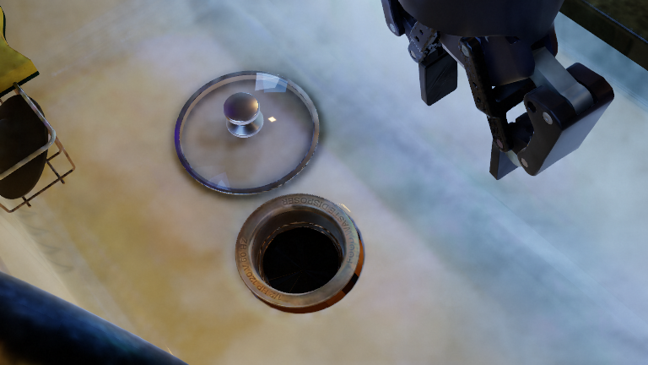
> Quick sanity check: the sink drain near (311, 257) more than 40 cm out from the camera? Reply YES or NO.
YES
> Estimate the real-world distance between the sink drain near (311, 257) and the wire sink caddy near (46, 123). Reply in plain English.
Best guess: 28.2 cm.
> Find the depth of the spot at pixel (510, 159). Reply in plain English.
33.3 cm.
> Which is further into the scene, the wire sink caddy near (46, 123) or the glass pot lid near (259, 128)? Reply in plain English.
The glass pot lid is the farther one.
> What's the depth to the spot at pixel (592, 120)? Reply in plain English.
The depth is 27.3 cm.
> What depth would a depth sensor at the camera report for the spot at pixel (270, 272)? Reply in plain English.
Looks like 64.1 cm.
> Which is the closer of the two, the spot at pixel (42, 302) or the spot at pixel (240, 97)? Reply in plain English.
It's the spot at pixel (42, 302).
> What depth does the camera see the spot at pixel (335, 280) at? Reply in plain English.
The depth is 58.2 cm.
